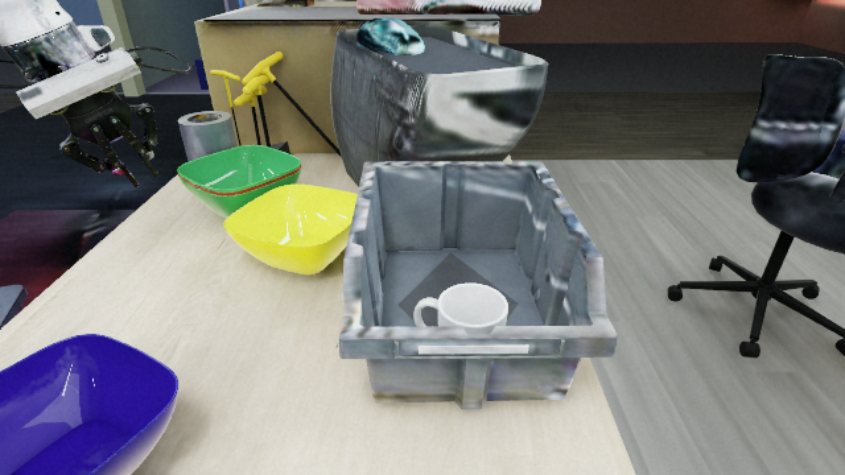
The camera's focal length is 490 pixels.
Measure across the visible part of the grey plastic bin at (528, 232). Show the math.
Real span: about 28.1 cm
Edges: (343, 285), (604, 285)
Span in pixels = 604 - 343 = 261 px
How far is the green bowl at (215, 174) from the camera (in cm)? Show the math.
Real span: about 19.8 cm
Edges: (191, 182), (288, 154)
Span in pixels = sqrt((288 - 191)^2 + (182 - 154)^2) = 101 px
Distance = focal length * real span / span in pixels = 490 * 19.8 / 101 = 96.1 cm
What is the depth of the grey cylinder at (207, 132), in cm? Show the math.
Real span: about 10.6 cm
Edges: (182, 139), (233, 126)
Span in pixels = sqrt((233 - 182)^2 + (139 - 126)^2) = 53 px
Distance = focal length * real span / span in pixels = 490 * 10.6 / 53 = 98.0 cm
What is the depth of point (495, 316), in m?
0.578
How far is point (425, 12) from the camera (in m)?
1.181
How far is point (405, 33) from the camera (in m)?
0.968
